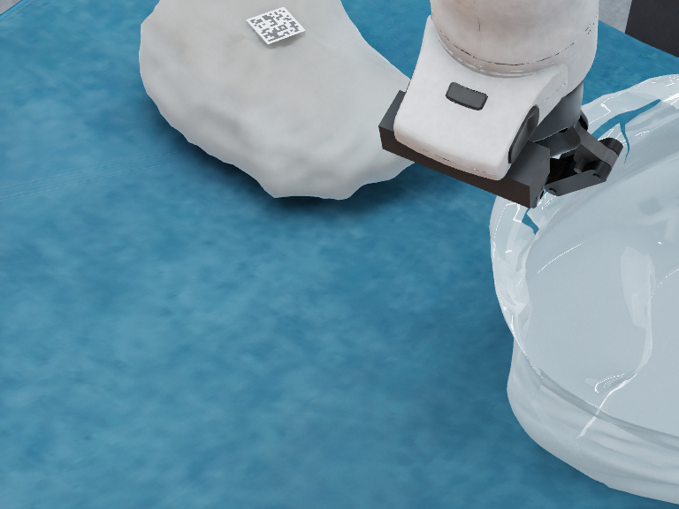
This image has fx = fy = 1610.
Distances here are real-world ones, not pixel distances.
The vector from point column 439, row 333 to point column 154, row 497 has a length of 23 cm.
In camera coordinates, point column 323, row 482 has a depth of 100 cm.
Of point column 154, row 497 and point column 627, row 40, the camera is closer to point column 154, row 497.
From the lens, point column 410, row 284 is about 112 cm away.
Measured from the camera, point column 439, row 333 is 109 cm away.
